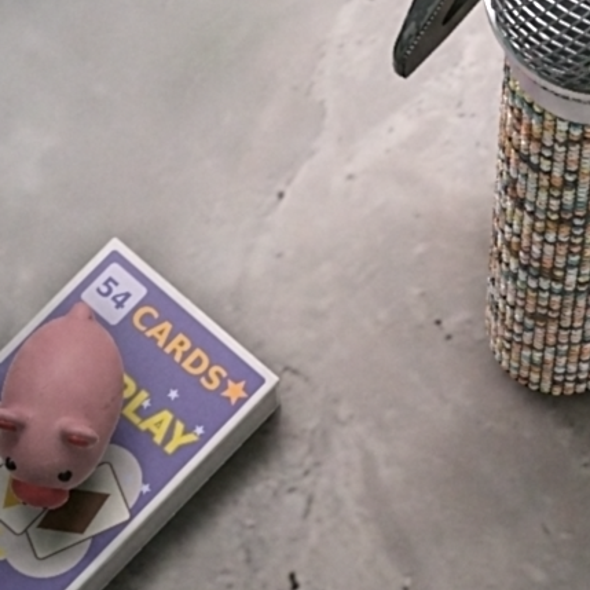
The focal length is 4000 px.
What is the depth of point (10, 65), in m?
1.009
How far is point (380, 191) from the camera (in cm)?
100.5
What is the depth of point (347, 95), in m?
1.013
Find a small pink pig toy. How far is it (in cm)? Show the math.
Location: (68, 387)
Edges: (26, 504), (92, 308)
Size in pixels = sqrt((92 - 26)**2 + (504 - 308)**2) = 207 px
Physical size ~ 4.8 cm
Depth = focal length * physical size / size in pixels = 4000 * 4.8 / 207 = 92.8 cm
